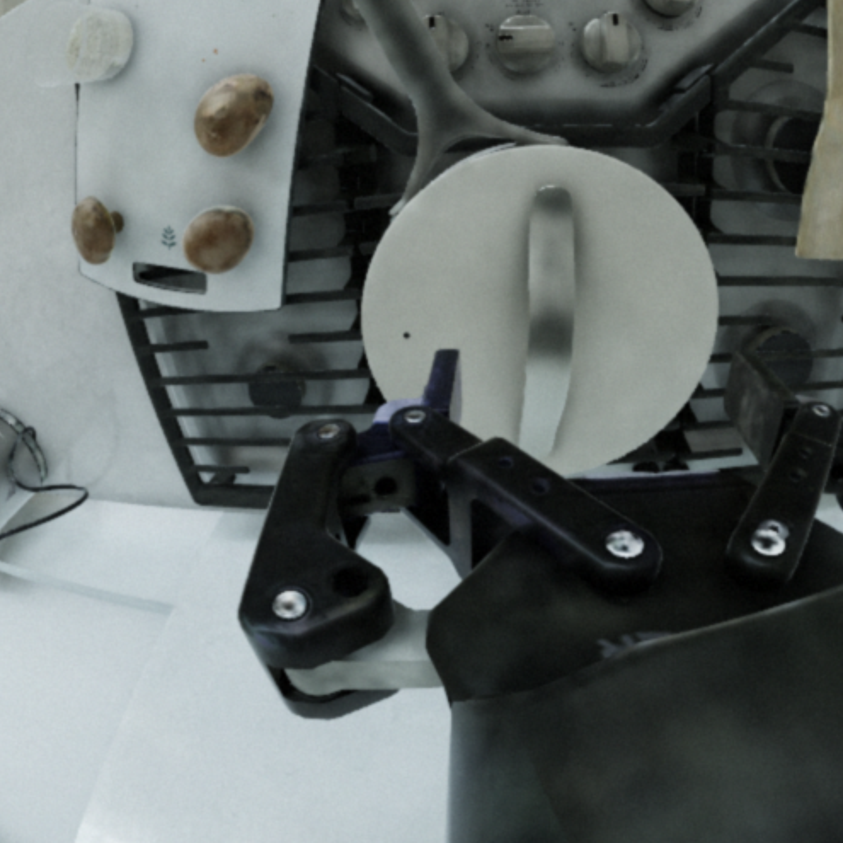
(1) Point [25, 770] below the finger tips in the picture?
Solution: Yes.
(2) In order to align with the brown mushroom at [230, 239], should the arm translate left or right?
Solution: left
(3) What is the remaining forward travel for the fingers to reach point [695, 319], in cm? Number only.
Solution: 10.7
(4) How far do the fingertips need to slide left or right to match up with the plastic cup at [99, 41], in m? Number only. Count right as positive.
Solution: -0.310
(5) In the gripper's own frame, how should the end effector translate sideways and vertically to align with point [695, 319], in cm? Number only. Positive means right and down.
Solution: [8.0, 2.6]
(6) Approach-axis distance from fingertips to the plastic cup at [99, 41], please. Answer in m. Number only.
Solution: 0.158
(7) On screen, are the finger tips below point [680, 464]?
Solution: No.
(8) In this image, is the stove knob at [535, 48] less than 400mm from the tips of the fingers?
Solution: Yes.
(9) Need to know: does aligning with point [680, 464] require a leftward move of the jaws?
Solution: No.
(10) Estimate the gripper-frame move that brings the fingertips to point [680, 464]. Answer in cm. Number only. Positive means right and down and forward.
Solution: [16.5, 25.0, 26.8]
